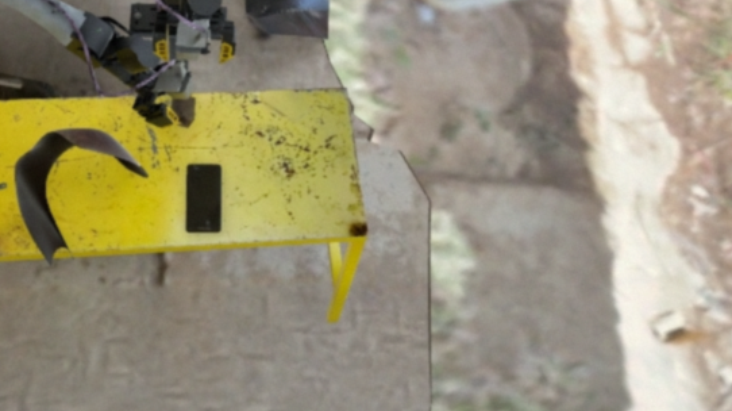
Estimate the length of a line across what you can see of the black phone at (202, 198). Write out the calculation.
Physical size ≈ 6.9 cm
Edges: (186, 198), (221, 198)
Size in pixels = 221 - 186 = 35 px
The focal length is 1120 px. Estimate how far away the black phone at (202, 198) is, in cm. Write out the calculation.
Depth = focal length × physical size / size in pixels = 1120 × 6.9 / 35 = 220.8 cm
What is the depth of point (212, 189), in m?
2.25
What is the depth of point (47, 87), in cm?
286.2
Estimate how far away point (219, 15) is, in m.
2.03
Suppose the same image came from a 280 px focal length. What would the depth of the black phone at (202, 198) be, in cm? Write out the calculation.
Depth = focal length × physical size / size in pixels = 280 × 6.9 / 35 = 55.2 cm
